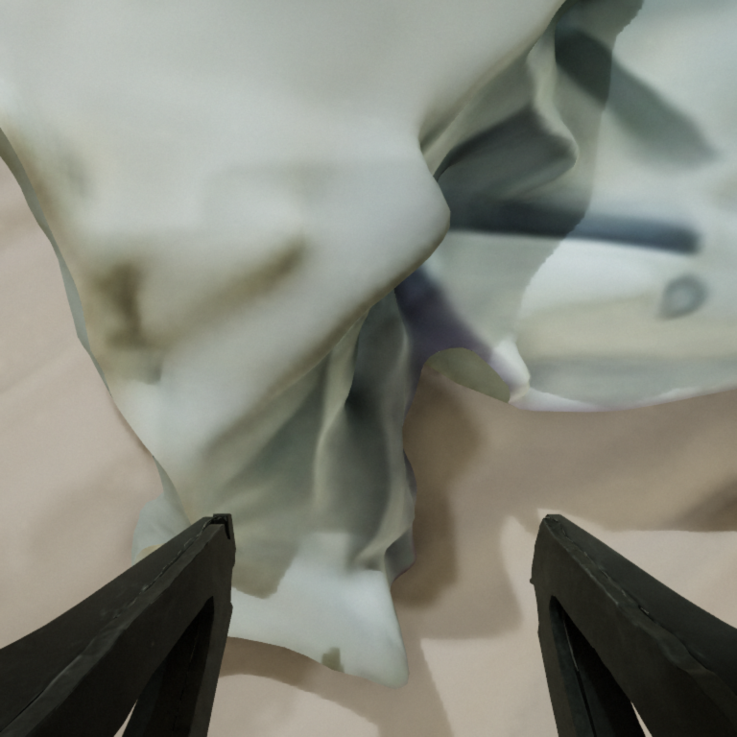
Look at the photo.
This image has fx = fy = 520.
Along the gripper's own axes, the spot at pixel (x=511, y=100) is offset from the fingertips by 27 mm right, 74 mm up and 53 mm forward.
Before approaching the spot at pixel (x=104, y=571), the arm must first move 106 mm left and 87 mm down.
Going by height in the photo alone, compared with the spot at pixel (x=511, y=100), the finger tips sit lower.
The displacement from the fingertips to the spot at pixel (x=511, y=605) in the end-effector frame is 49 mm right, 94 mm down and 65 mm forward.
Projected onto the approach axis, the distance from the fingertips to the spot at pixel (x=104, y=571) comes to 70 mm.
